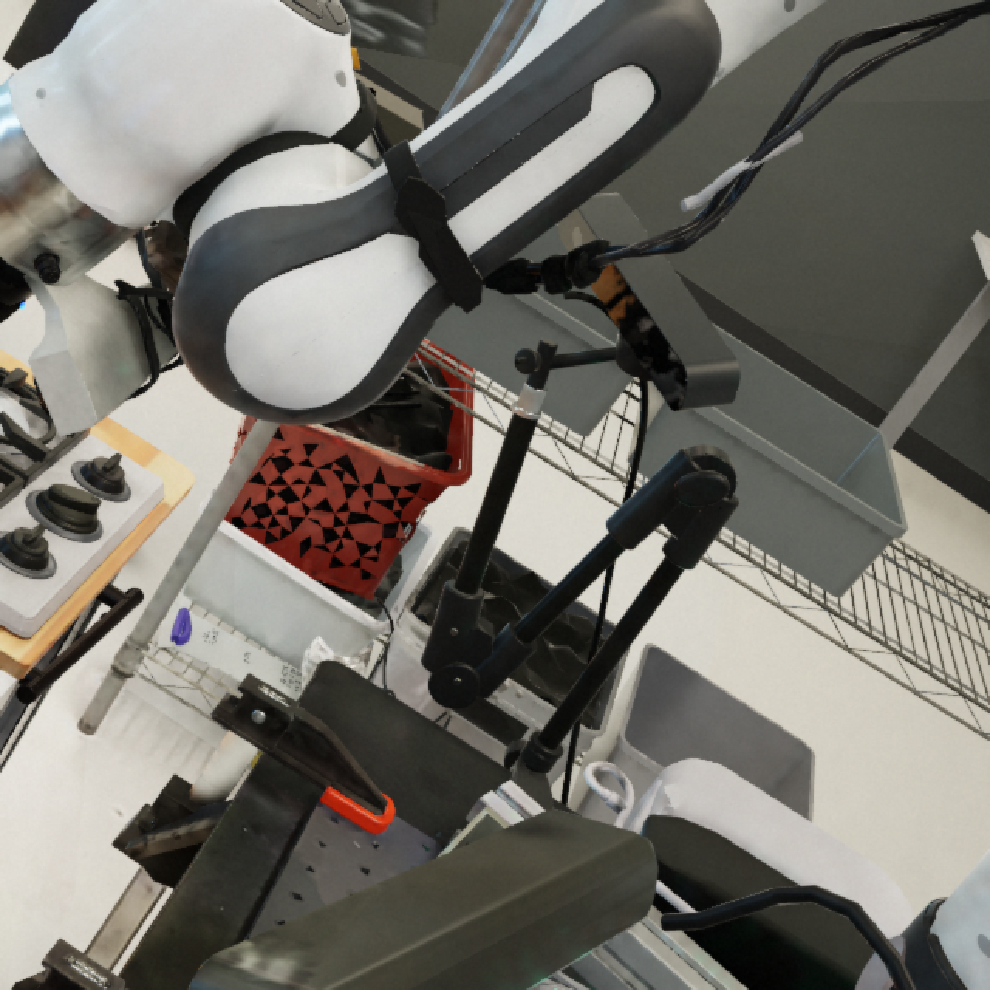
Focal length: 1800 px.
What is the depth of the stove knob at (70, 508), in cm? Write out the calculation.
Physical size: about 4.6 cm
Edge pixels: (35, 497), (97, 517)
Apparent size = sqrt((97 - 35)^2 + (517 - 497)^2) = 65 px
Distance = focal length * physical size / apparent size = 1800 * 4.6 / 65 = 127.4 cm
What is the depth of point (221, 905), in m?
0.842
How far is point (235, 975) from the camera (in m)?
0.384
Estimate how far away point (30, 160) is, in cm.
77.7
